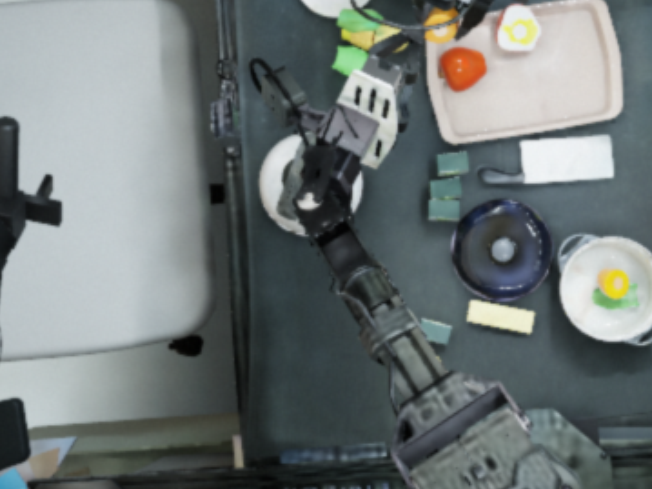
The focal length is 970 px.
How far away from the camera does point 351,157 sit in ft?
3.074

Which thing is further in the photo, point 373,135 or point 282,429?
point 282,429

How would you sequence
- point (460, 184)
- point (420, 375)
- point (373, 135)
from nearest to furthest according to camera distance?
point (420, 375) < point (373, 135) < point (460, 184)

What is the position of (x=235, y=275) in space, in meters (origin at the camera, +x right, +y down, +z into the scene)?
(-0.111, 0.038, 1.187)

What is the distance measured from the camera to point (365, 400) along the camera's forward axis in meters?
1.163

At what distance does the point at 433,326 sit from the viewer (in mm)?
1121

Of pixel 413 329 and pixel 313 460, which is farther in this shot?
pixel 313 460

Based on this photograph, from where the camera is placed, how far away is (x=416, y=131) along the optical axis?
3.842ft

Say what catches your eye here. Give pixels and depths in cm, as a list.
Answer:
- halved toy apple [514, 20]: 113.2 cm
- white toy cleaver [554, 162]: 114.4 cm
- red toy tomato [462, 73]: 113.9 cm
- pink rectangular tray [574, 39]: 115.4 cm
- dark blue pot lid [516, 240]: 113.8 cm
- white pot [651, 313]: 108.6 cm

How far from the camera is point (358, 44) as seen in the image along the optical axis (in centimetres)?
116.0

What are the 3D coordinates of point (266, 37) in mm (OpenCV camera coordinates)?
(-73, -253, 1196)

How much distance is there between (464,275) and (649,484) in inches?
12.86

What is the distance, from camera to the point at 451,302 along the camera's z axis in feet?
3.797

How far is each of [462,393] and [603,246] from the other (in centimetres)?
46.4

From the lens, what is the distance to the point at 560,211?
1149 millimetres

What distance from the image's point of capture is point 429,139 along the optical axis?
1.169 metres

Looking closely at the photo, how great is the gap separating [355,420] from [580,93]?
0.474 m

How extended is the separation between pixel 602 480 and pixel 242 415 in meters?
0.428
